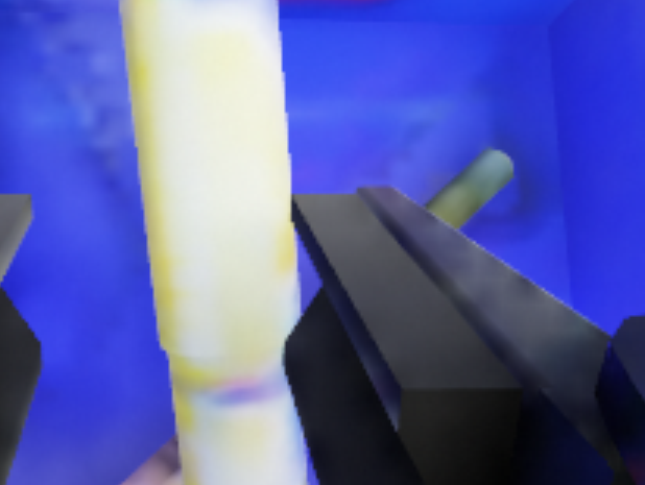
Q: How far away does the spot at column 1, row 392 sit from the point where this was shot?
A: 8.7 centimeters
B: 14.4 centimeters
A: A
Q: How far away does the spot at column 640, row 139 sit from the point where this was shot?
A: 16.3 centimeters
B: 7.6 centimeters
C: 34.7 centimeters
D: 3.6 centimeters
A: A
Q: How far away does the spot at column 295, row 348 sit from the point where this was shot?
A: 10.6 centimeters
B: 6.8 centimeters
C: 16.5 centimeters
A: A
Q: How far away does the spot at column 104, row 395 sit from the point where this was shot?
A: 38.2 centimeters
B: 60.8 centimeters
C: 15.1 centimeters
D: 24.1 centimeters
A: C
Q: How far away does the spot at column 64, row 295 sit from the point where this was shot?
A: 15.4 centimeters
B: 8.5 centimeters
C: 4.6 centimeters
D: 2.5 centimeters
A: A
Q: How far away does the spot at column 98, row 314 sit from the point where this was shot?
A: 7.9 centimeters
B: 30.3 centimeters
C: 59.4 centimeters
D: 15.5 centimeters
A: D
